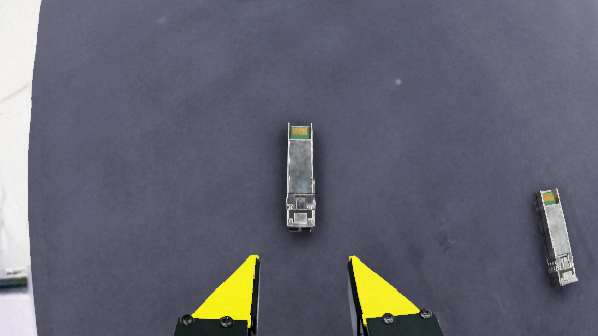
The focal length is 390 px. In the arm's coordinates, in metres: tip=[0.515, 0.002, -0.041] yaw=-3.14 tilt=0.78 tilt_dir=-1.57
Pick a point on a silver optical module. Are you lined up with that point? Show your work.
Silver optical module: at (562, 268)
Going straight down, the gripper lands at: (300, 288)
Gap right in the picture ≈ 0.144 m
Gap up in the picture ≈ -0.004 m
Picture right, in the arm's axes = (cos(yaw), sin(yaw)) = (cos(-3.14), sin(-3.14)) = (-1.000, -0.002)
Picture up, in the arm's axes = (-sin(yaw), cos(yaw)) = (0.002, -1.000)
Move = gap right × picture right + gap up × picture up = 0.144 × (-1.000, -0.002) + (-0.004) × (0.002, -1.000) = (-0.144, 0.004) m
Goal = tip + move = (0.515, 0.002) + (-0.144, 0.004) = (0.371, 0.006) m
Length of the move = √((-0.144)² + 0.004²) = 0.144 m
Lined up (within 0.02 m)? 0.144 ≥ 0.02, so no
